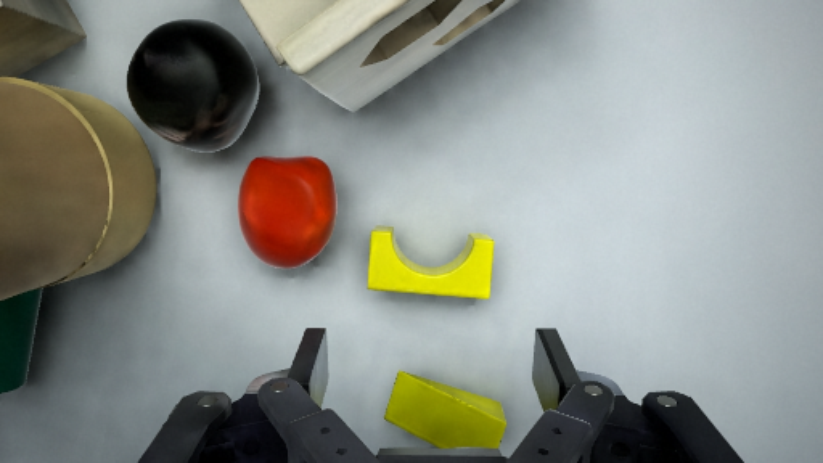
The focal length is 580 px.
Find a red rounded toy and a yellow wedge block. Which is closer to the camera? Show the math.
Red rounded toy: pixel (288, 237), depth: about 26.6 cm
Yellow wedge block: pixel (450, 418), depth: about 30.7 cm
Comparison: 26.6 < 30.7
Answer: red rounded toy
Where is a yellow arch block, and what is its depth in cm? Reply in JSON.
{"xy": [434, 280], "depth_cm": 28.2}
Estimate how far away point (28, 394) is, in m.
0.33
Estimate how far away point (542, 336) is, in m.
0.20
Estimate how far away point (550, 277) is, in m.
0.31
